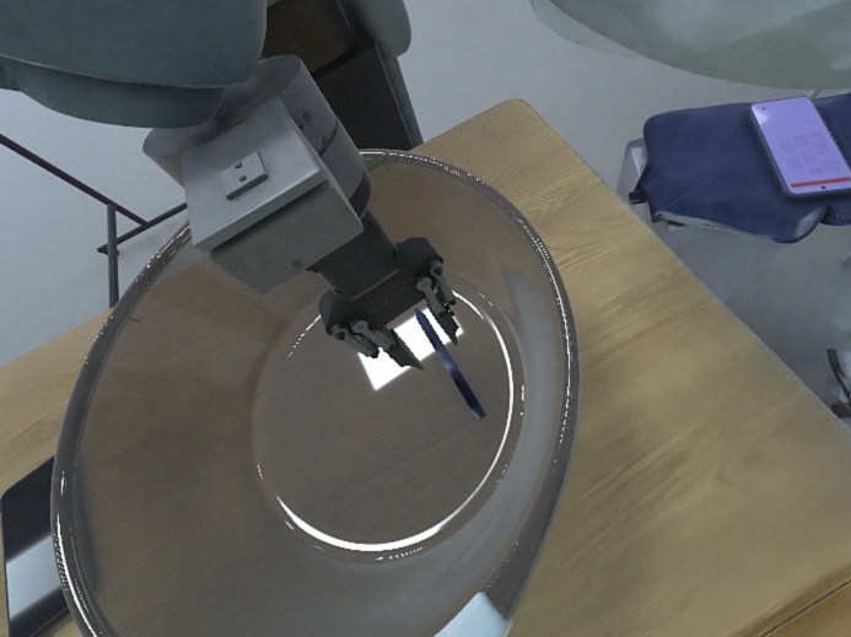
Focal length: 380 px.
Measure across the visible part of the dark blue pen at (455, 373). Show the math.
Actual span ≈ 13.6 cm
Edge pixels: (416, 308), (482, 418)
Span in the image = √((482 - 416)² + (418 - 308)²) = 128 px
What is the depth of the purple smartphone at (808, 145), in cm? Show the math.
Actual span ≈ 8.5 cm
Edge pixels: (767, 163), (831, 135)
Span in the image = √((831 - 767)² + (163 - 135)²) = 70 px
Depth = focal length × actual span / span in the image = 380 × 8.5 / 70 = 46.1 cm
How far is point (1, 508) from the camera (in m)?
0.406
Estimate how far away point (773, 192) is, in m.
0.473
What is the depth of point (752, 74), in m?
0.140
